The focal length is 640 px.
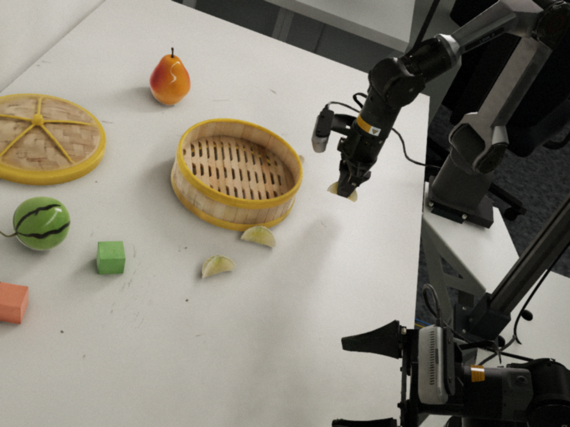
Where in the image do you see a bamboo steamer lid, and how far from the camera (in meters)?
[58,140], 1.042 meters

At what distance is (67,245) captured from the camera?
0.931 meters

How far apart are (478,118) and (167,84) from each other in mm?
576

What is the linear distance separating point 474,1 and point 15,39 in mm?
1450

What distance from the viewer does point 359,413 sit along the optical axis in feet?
2.838

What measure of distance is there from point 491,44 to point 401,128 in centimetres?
76.1

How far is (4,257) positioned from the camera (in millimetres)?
886

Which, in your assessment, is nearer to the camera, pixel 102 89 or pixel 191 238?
pixel 191 238

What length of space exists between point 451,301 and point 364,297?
1249 mm

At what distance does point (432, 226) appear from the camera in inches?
48.88

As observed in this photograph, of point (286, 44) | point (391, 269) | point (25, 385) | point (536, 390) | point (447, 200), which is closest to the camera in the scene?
point (536, 390)

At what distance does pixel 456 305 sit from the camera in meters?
1.087

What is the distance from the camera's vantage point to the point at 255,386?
850 mm

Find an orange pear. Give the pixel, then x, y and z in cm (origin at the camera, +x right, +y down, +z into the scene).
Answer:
(165, 82), at (-22.4, -24.6, 120.3)

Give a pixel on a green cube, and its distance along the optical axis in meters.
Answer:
[109,260], 0.894 meters

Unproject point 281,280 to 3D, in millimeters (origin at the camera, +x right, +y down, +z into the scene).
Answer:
(-5, 104, 1000)

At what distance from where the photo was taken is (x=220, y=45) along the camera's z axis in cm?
146.9

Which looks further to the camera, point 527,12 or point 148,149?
point 148,149

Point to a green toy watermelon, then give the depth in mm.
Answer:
(35, 221), 860 mm

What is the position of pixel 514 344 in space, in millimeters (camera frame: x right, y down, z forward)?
(382, 220, 1072)

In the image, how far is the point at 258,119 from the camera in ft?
4.261
